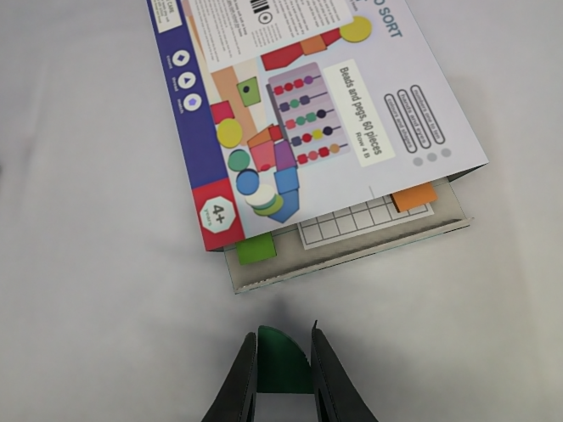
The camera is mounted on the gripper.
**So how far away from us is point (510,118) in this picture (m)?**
0.16

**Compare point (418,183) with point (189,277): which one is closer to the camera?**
point (418,183)

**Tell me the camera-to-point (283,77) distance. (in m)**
0.14

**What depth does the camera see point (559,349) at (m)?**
0.13

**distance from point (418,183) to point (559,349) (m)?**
0.13

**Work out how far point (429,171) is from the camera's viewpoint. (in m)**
0.12

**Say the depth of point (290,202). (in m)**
0.12

